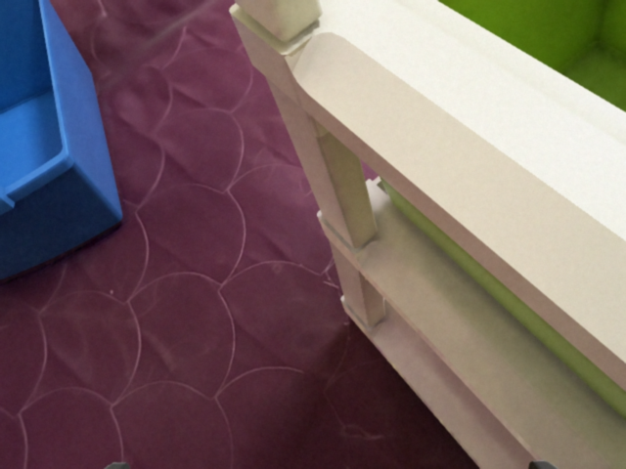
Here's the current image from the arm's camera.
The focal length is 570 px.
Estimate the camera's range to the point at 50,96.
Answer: 836 mm
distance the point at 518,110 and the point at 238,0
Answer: 117 mm
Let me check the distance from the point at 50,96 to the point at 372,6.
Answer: 753 mm
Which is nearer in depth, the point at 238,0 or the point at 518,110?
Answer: the point at 518,110
